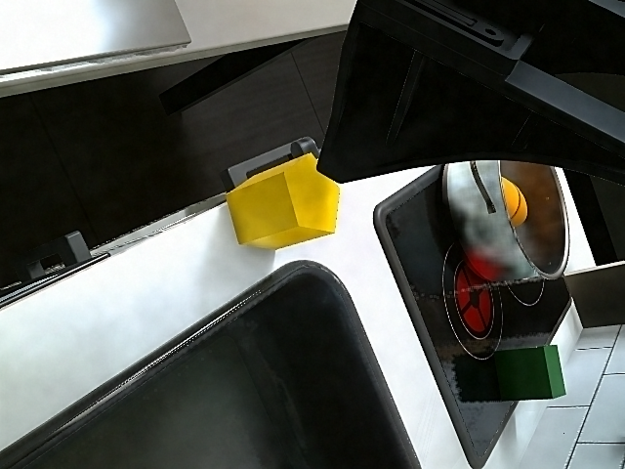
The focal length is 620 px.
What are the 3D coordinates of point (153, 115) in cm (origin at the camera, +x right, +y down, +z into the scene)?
(-25.2, -18.8, 99.0)

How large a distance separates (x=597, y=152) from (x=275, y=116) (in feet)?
3.50

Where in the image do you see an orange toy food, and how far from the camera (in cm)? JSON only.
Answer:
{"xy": [517, 221], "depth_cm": 48.5}

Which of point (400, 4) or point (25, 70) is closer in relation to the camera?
point (400, 4)

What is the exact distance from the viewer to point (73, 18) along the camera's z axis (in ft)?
1.31

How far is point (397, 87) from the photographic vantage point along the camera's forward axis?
0.21 m

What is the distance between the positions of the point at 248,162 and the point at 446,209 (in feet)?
0.65

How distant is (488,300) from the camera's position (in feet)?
1.59

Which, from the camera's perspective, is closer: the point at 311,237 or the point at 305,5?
the point at 311,237

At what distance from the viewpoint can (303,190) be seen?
286 mm

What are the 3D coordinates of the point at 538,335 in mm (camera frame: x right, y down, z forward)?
(197, 88, 544)

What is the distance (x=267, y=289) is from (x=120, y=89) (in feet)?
2.45

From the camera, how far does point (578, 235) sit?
27.35 inches

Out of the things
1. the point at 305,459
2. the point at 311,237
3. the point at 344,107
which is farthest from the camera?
the point at 305,459

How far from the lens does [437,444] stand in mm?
396

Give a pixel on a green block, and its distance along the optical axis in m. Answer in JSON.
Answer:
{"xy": [525, 373], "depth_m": 0.455}

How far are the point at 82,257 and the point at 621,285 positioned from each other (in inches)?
19.38

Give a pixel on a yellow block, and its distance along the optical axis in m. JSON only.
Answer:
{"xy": [304, 202], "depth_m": 0.284}

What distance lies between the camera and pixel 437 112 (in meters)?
0.21

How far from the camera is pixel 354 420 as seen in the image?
0.37 meters
